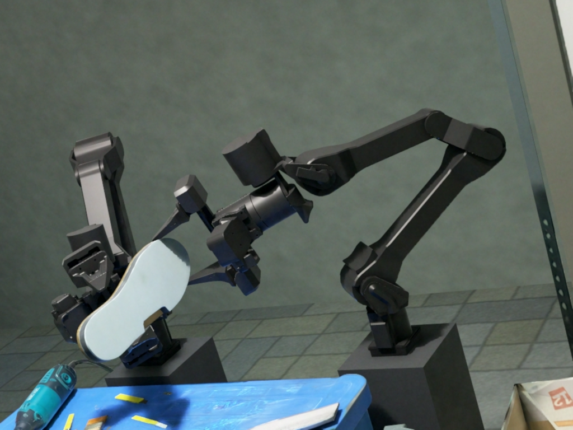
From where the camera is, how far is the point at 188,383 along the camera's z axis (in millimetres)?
1801

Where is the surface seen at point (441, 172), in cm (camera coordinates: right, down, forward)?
(22.8, -6.3, 157.2)

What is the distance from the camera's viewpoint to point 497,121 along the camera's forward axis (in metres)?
2.841

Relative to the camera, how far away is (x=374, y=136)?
1.522 meters

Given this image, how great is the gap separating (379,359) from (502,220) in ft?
4.747

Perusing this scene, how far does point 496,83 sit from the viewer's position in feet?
9.194

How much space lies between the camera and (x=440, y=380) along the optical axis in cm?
156.1

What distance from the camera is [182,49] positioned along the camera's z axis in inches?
125.90

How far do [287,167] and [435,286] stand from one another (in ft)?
5.642

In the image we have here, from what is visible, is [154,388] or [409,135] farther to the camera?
[154,388]

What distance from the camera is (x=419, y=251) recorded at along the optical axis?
10.152 feet

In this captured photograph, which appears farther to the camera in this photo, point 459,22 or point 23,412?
point 459,22

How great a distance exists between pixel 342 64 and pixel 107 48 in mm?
792

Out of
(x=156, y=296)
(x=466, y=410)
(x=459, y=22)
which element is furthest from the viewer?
(x=459, y=22)

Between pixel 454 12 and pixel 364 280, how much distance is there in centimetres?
142.7

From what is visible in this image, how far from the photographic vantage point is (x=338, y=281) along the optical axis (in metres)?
3.260

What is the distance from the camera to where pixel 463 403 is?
63.81 inches

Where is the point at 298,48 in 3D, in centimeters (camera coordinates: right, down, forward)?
(3.4, -46.8, 302.4)

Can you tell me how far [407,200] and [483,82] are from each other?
42.4 centimetres

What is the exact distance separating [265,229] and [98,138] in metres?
0.440

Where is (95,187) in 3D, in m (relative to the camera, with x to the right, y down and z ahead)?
(-0.308, -0.044, 1.731)

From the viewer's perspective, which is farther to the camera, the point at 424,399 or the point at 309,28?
the point at 309,28

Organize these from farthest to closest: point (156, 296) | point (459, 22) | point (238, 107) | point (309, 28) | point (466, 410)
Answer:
point (238, 107) → point (309, 28) → point (459, 22) → point (466, 410) → point (156, 296)
